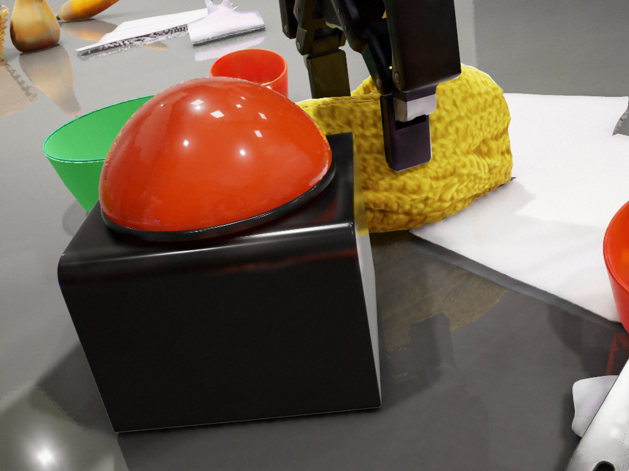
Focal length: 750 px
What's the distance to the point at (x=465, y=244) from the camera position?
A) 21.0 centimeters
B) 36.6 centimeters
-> B) 36.6 centimeters
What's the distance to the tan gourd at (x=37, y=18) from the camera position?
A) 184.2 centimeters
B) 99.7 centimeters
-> B) 99.7 centimeters
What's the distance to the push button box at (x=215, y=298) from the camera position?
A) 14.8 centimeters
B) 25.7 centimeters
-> B) 25.7 centimeters
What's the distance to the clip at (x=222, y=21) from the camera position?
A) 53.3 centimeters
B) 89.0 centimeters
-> B) 89.0 centimeters
